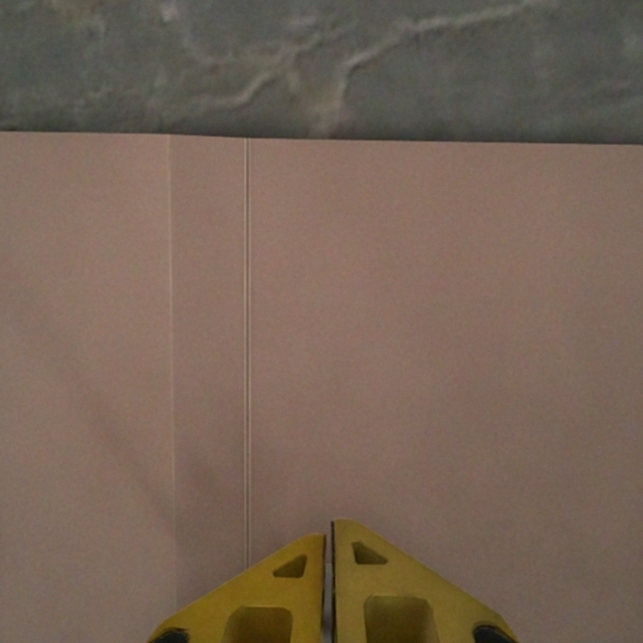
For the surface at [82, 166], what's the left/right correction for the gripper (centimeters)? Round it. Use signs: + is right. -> -6
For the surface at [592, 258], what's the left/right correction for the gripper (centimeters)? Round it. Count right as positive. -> 7
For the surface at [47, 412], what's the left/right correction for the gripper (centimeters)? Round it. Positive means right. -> -7
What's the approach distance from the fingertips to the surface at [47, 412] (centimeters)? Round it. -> 3
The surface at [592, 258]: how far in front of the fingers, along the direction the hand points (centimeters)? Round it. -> 6
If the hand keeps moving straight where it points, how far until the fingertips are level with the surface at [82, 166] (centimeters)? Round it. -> 6
